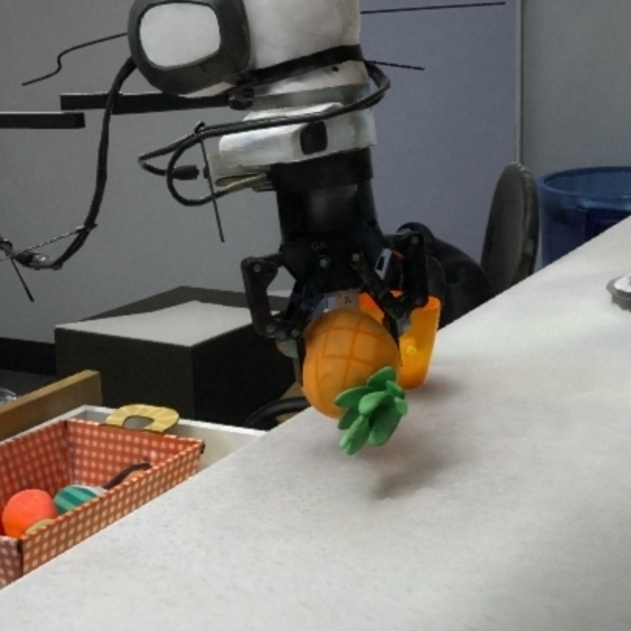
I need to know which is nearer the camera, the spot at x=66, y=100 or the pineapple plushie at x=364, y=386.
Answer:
pineapple plushie at x=364, y=386
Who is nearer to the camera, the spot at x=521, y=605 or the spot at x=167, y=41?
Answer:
spot at x=521, y=605
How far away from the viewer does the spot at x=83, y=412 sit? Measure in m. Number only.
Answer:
1.29
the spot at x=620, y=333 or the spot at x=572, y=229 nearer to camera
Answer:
spot at x=620, y=333
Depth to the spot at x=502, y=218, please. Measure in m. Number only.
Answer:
1.96
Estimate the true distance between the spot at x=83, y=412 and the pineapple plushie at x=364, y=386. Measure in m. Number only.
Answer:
0.50
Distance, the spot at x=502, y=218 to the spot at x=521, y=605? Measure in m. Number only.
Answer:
1.34
